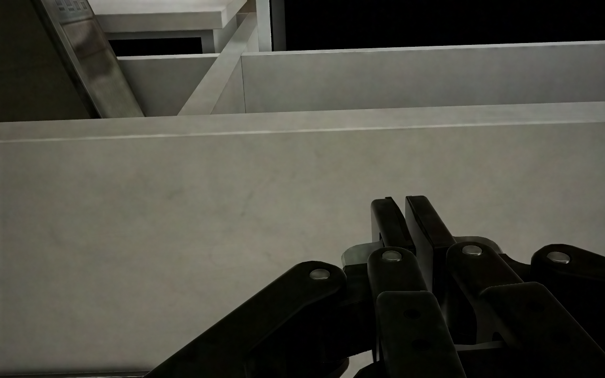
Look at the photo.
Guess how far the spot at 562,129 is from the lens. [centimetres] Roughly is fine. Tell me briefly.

26cm from the camera.

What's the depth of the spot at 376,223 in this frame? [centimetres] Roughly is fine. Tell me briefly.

Looks like 16cm.

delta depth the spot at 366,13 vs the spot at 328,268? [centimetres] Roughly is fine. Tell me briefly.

54cm farther.

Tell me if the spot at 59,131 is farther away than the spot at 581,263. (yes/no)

Yes

